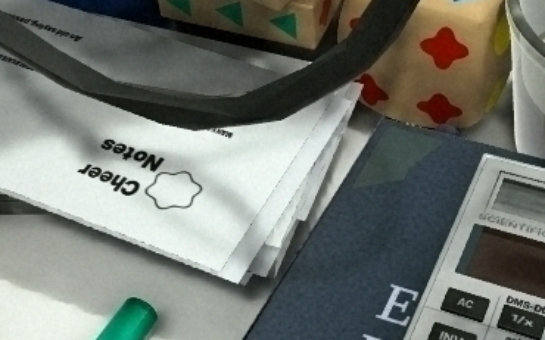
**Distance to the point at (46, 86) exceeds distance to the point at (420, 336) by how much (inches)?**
3.0 inches

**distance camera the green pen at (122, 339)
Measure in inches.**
10.1 inches

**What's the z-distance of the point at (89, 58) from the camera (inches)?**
11.8 inches

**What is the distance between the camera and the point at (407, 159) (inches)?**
10.7 inches

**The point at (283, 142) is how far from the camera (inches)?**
10.8 inches

